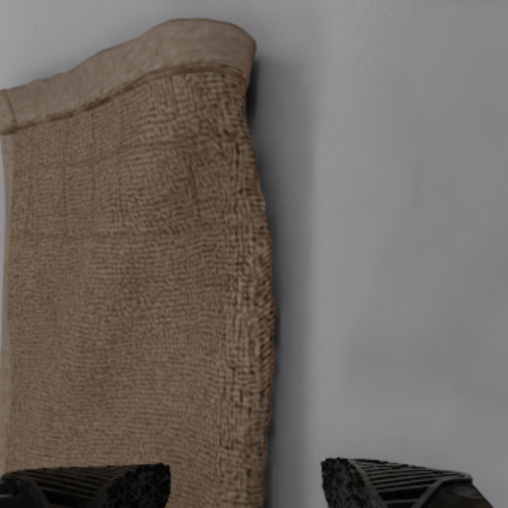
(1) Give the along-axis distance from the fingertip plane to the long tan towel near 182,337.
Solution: 0.053 metres
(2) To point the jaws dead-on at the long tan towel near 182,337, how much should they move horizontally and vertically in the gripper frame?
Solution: left 0.026 metres; up 0.031 metres
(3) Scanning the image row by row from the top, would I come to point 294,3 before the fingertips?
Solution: yes
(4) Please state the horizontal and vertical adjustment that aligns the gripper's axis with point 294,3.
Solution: right 0.016 metres; up 0.151 metres
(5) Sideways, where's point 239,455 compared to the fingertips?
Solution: left 0.003 metres
